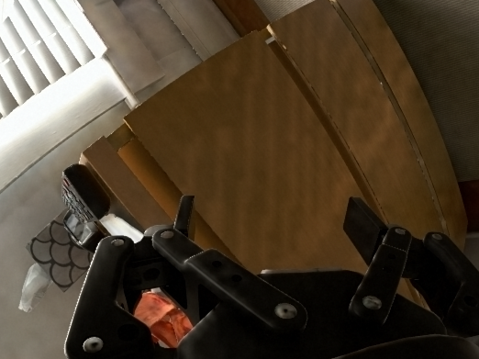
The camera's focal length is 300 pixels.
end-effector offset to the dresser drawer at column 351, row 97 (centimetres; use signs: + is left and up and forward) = -17, +4, +28
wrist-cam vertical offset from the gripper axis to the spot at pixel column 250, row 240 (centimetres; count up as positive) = -8
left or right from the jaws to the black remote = left
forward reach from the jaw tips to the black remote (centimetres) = 4
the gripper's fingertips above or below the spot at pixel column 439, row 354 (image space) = above
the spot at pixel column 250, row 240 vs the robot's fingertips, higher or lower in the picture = lower
